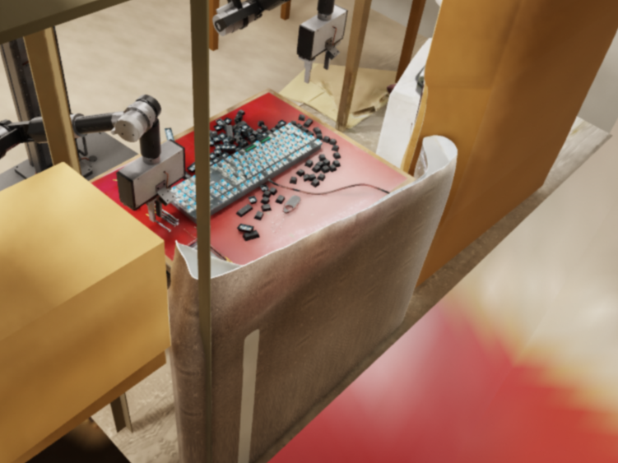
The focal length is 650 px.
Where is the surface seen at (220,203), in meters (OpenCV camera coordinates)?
(-0.207, -0.066, 1.524)

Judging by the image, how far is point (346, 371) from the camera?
6.975 feet

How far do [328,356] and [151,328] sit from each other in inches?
33.80

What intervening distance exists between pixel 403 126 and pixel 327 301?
1303 mm

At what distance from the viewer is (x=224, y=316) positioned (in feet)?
4.12

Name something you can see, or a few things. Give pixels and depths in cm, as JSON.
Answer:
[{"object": "keyboard", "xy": [292, 141], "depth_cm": 170.8}, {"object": "curved upright sheet", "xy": [268, 380], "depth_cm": 162.4}, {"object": "carton", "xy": [20, 330], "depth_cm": 87.3}]

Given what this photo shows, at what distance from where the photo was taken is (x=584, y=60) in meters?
2.21

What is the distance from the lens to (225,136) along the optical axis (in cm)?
171.8

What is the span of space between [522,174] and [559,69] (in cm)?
53.7

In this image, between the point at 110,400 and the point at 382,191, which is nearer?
the point at 110,400

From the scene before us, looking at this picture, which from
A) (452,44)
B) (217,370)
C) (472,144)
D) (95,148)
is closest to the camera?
(217,370)

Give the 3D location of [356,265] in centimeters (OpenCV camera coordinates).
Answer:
(11.9, 8.5, 162.9)

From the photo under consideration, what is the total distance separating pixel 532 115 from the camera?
6.995ft

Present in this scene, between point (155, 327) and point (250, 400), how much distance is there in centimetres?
55.4

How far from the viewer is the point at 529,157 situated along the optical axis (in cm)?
243.2

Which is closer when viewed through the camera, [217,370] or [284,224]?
[217,370]

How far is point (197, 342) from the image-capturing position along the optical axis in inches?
49.91

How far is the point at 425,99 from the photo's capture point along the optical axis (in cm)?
188.8
